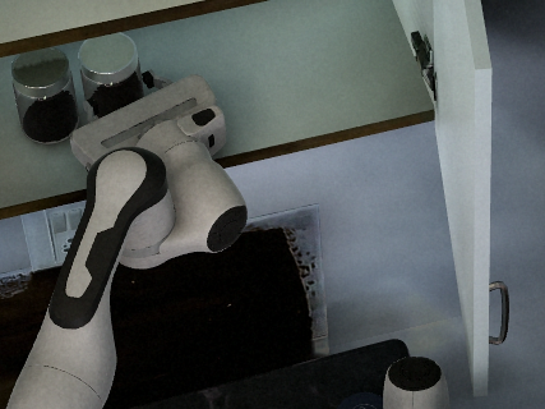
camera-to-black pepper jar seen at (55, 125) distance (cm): 334
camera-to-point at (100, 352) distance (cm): 305
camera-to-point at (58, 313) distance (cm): 304
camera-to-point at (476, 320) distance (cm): 298
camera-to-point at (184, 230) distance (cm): 317
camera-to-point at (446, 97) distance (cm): 312
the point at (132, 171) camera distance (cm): 310
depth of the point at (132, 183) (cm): 309
